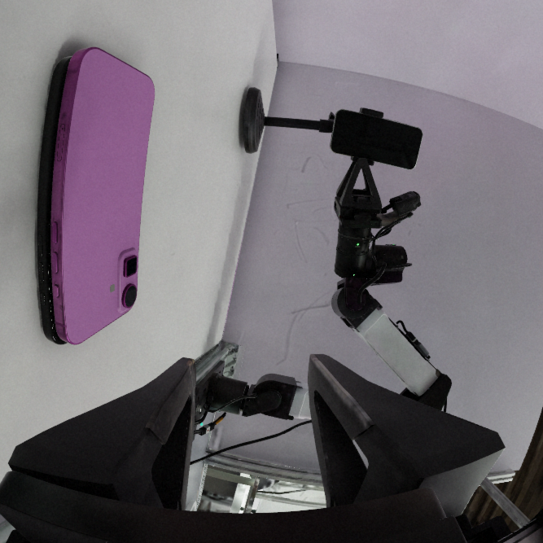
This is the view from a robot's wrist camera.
How far from the tips of my gripper is the phone @ (383, 132)? Report lengths in inches. No need to be exact. Number only. 18
How do I reposition the tool tip sideways and up or down so it's aimed at the black phone @ (56, 89)? Report lengths in inches. No need to be exact. Number only. Use signs: + is right and down. -3, -4
Move the jaws to point at point (135, 108): how far each way? Report lengths in inches. No need to be exact. Number only. Count right and down as positive. -3, -4
From the tips of the fingers, how far is it to point (211, 30)? Report lengths in inches. No need to be exact. Number only. 12
Suppose you drive the end effector forward by 2 inches. Would you still come up short of the black phone @ (56, 89)? No.
Operator check: point (2, 166) left or right of TCP? left
